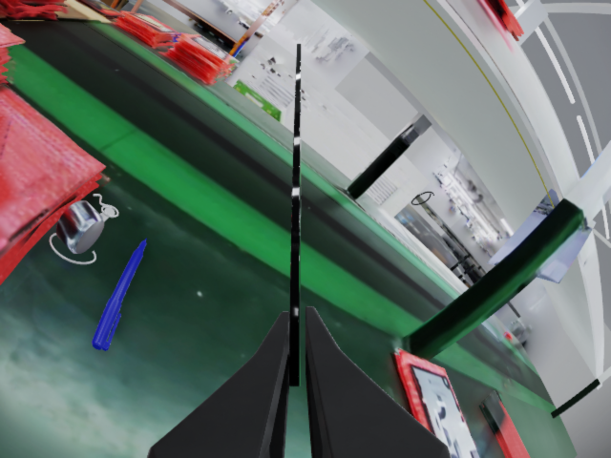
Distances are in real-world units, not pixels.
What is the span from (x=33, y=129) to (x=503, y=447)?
105.8 cm

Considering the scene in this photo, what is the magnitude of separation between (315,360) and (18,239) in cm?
23.3

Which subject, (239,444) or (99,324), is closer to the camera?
(239,444)

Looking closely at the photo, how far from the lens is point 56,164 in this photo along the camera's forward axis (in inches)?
8.53

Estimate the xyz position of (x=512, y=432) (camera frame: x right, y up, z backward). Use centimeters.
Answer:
(57.8, -57.0, -55.0)

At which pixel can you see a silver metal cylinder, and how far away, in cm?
[84,231], 19.7 cm

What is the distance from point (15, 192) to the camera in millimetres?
164

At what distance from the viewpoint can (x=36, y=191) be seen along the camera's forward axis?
0.600 feet

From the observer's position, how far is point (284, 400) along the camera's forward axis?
8.8 cm

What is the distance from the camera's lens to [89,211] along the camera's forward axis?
0.676ft

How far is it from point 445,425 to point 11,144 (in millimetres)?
686

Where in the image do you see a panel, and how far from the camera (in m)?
(453,427), 0.388 m

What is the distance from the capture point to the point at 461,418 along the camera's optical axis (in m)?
0.429

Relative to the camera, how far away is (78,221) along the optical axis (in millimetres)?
195

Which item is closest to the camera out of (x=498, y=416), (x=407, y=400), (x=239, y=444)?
(x=239, y=444)

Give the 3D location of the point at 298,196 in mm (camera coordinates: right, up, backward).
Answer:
(-3, 15, -133)

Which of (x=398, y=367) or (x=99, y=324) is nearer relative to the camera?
(x=99, y=324)

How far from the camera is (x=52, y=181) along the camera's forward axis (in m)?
0.203
